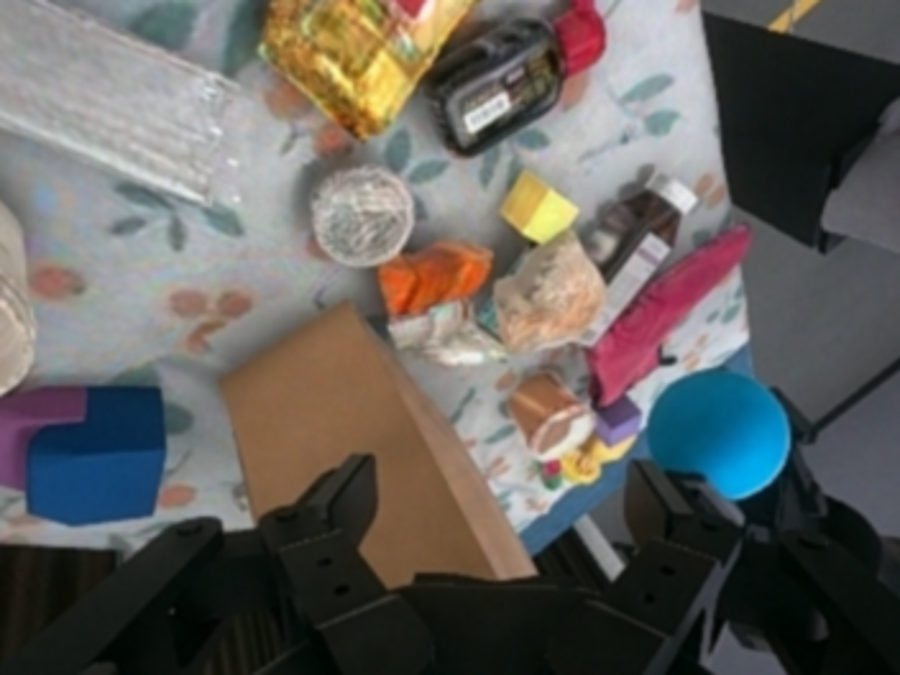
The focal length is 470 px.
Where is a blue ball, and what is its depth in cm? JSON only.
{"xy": [722, 410], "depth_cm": 19.5}
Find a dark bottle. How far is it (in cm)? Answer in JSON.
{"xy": [510, 60], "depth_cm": 24.2}
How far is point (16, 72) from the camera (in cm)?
16.0
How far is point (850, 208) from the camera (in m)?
0.524
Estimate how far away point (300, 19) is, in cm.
18.3
